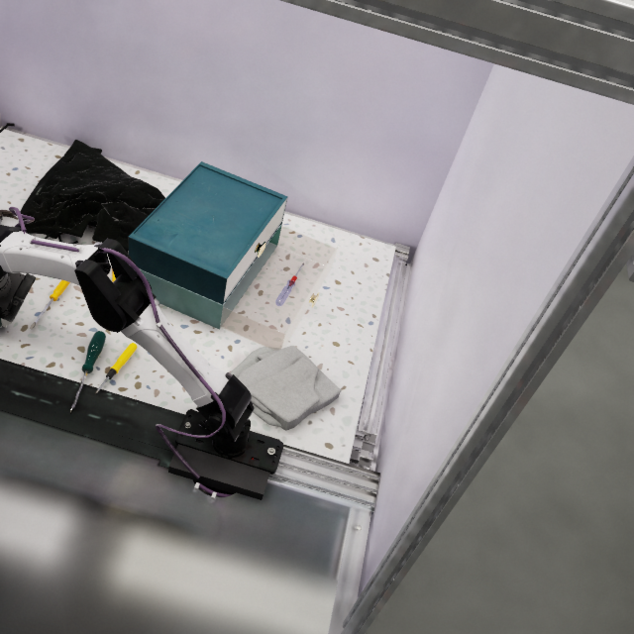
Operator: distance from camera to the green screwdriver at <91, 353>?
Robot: About 1.41 m
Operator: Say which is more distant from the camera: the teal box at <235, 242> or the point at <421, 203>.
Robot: The point at <421, 203>
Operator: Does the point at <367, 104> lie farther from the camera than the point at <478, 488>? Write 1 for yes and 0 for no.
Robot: 0
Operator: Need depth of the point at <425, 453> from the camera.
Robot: About 1.03 m
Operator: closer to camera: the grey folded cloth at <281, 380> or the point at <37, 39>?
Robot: The grey folded cloth at <281, 380>
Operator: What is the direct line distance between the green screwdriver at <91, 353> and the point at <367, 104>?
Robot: About 0.84 m
